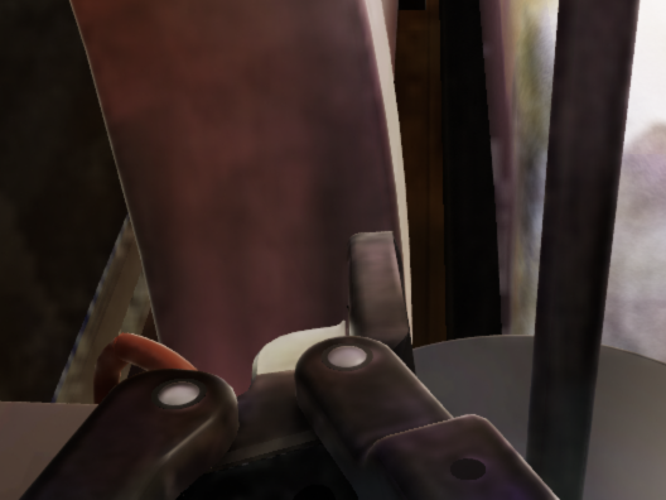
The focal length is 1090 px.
Question: How far forward along the approach axis does the point at (206,336) sit relative to the gripper's fingertips?
(1) 215 mm (2) 406 mm
Answer: 1

Question: Would lining up on the point at (206,336) mean heading right?
(1) No (2) Yes
Answer: 1

Question: how far up or down should you move the gripper, in its own frame, to line up on the point at (206,336)?
(1) down: 126 mm (2) up: 126 mm
Answer: 1

